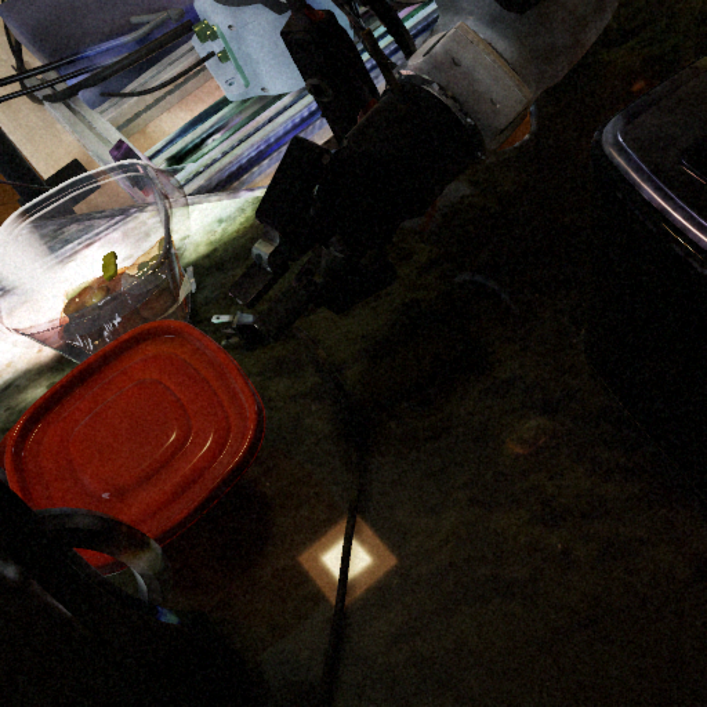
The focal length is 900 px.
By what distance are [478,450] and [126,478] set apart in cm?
21.9

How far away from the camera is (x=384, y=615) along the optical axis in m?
0.532

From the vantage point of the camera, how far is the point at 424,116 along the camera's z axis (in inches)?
22.60

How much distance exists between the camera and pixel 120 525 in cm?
42.7

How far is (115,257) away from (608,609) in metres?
0.453

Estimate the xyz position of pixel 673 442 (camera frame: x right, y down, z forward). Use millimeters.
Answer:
(176, 49, 495)

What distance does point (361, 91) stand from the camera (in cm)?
63.2

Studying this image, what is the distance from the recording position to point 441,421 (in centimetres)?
59.8

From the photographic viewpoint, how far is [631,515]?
1.707ft

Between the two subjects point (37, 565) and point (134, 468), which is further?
point (134, 468)

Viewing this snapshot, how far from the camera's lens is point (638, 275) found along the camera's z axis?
1.446 ft

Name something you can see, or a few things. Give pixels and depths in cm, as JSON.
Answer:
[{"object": "power cable", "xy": [352, 508], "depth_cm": 57.4}]

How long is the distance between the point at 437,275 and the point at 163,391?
227mm

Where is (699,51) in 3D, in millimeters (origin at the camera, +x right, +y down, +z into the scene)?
(280, -244, 727)

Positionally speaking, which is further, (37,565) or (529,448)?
(529,448)

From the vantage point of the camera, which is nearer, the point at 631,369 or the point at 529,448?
the point at 631,369

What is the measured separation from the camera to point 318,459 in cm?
61.2

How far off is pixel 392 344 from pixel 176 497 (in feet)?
0.666
